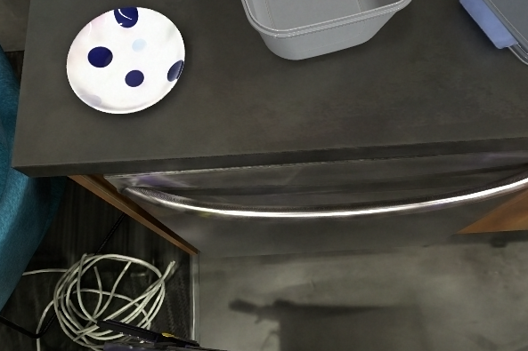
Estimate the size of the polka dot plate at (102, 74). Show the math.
True span ≈ 13.9 cm
Edges: (67, 60), (184, 60)
Span in the image = 184 - 67 = 117 px
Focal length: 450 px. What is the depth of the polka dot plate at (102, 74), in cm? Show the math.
Depth = focal length · true span / span in the image = 450 · 13.9 / 117 = 53.5 cm
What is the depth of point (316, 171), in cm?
56.0
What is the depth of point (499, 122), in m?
0.49
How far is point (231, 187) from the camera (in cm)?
60.2
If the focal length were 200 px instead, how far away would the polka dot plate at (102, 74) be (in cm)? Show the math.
Depth = focal length · true span / span in the image = 200 · 13.9 / 117 = 23.8 cm
